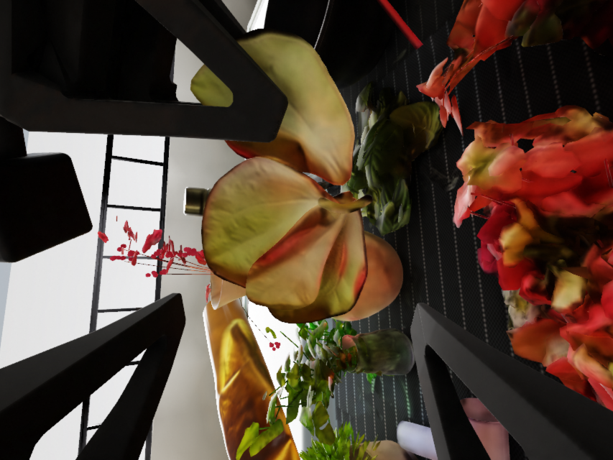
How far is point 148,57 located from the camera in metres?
0.123

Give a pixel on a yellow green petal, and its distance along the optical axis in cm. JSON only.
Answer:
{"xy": [315, 267], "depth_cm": 11.3}

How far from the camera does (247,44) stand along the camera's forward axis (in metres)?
0.098

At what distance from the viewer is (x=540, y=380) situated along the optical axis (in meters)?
0.065

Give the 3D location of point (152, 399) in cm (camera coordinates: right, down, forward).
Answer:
(-4.6, 5.2, 9.9)

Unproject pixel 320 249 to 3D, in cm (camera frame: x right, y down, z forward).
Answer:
(0.5, 0.7, 11.0)

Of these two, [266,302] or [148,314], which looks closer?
[148,314]

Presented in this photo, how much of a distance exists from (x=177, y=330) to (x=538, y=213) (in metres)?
0.177

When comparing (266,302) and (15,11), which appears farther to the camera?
(266,302)

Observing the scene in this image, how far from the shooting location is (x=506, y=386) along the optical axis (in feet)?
0.209

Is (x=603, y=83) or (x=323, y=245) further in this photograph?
(x=603, y=83)

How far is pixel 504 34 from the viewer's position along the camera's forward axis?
205 mm

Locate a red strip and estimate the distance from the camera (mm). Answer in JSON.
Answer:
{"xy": [397, 19], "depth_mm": 277}

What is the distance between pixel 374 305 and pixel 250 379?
45.1 cm

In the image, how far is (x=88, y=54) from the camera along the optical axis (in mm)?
98

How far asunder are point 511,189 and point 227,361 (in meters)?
0.674

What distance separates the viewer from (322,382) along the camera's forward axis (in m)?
0.278

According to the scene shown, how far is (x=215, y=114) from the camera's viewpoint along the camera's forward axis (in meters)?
0.099

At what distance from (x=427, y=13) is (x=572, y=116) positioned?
240 millimetres
